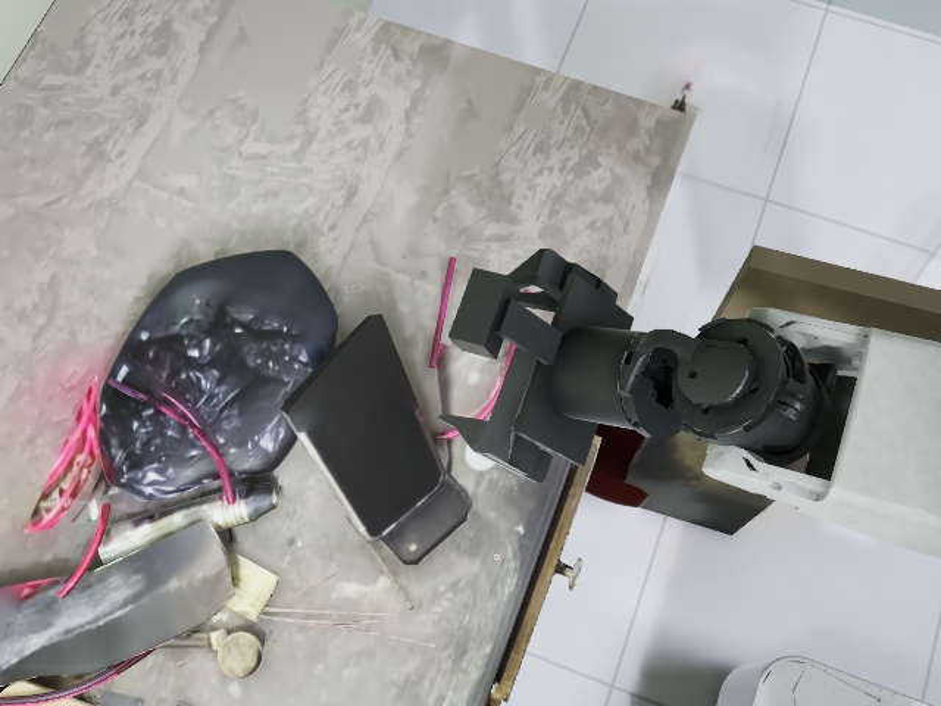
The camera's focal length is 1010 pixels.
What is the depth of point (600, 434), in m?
1.391
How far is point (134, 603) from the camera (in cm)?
73.1
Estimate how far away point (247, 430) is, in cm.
78.2
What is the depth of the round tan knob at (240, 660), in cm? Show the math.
Physical span ≈ 3.2 cm
Edge pixels: (240, 632), (240, 678)
Span in pixels = 678 − 632 = 46 px
Depth = focal length × physical span / span in pixels = 1010 × 3.2 / 46 = 70.3 cm
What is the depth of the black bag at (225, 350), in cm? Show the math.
Physical span ≈ 21.2 cm
Edge pixels: (164, 498), (267, 250)
Span in pixels = √((267 − 164)² + (498 − 250)²) = 269 px
Depth = focal length × physical span / span in pixels = 1010 × 21.2 / 269 = 79.6 cm
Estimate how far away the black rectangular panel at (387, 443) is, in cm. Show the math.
Physical span ≈ 8.8 cm
Edge pixels: (325, 482), (424, 420)
Span in pixels = √((424 − 325)² + (482 − 420)²) = 117 px
Depth = focal length × physical span / span in pixels = 1010 × 8.8 / 117 = 76.0 cm
